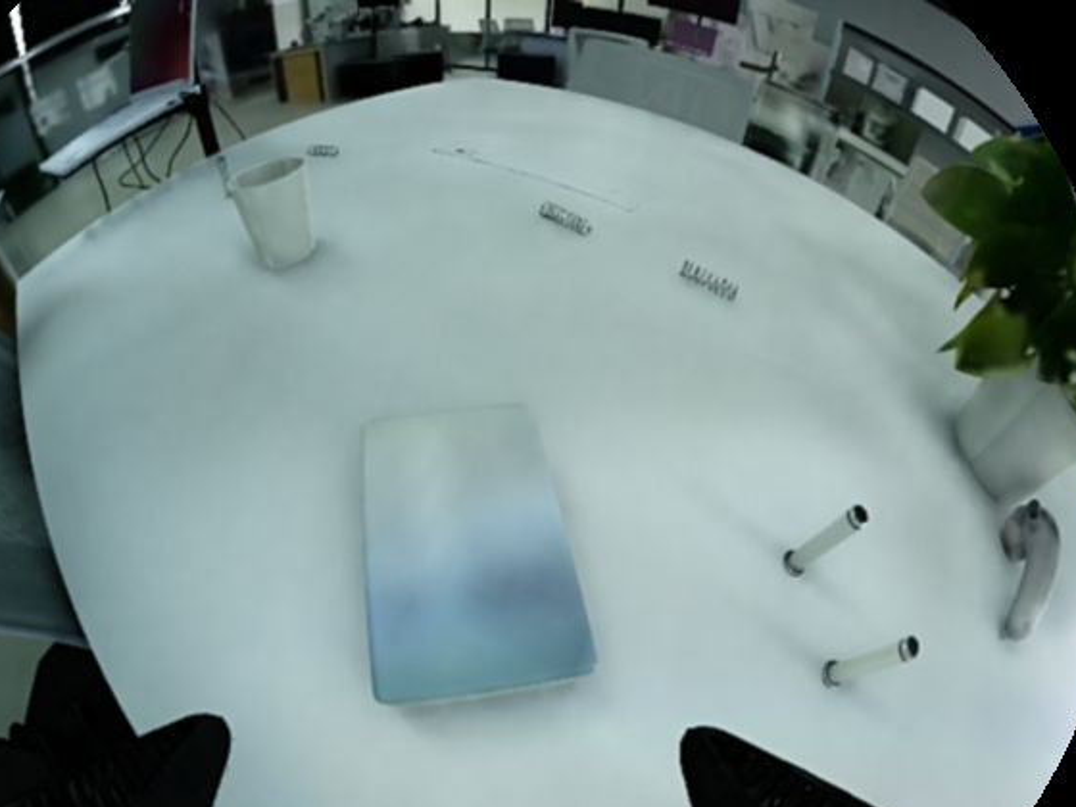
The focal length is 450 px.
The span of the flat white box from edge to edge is 79 mm.
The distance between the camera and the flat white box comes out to 152 mm.
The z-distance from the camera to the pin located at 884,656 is 124 mm.
